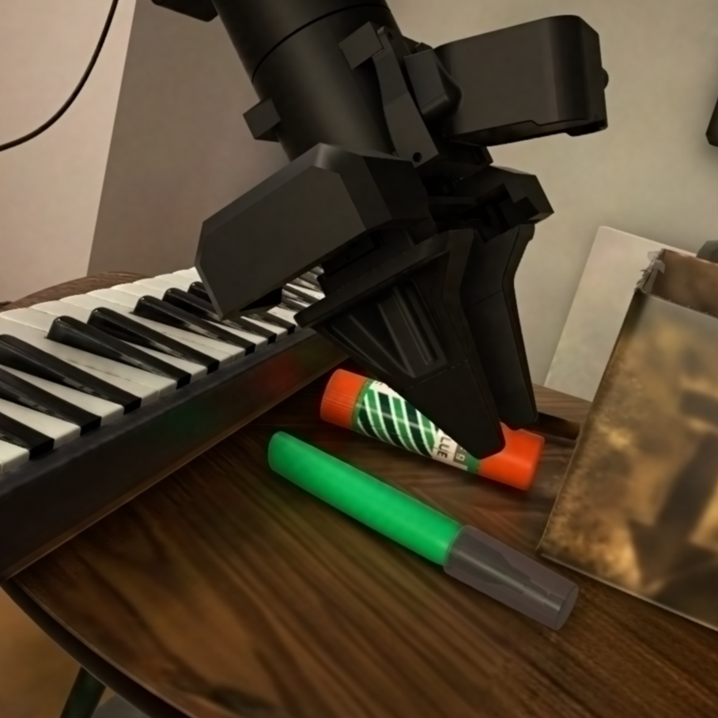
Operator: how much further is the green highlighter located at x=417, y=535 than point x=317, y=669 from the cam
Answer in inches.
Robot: 2.5 inches.
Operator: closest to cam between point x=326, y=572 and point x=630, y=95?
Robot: Point x=326, y=572.
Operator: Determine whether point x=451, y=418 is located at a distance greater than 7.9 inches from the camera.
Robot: Yes.
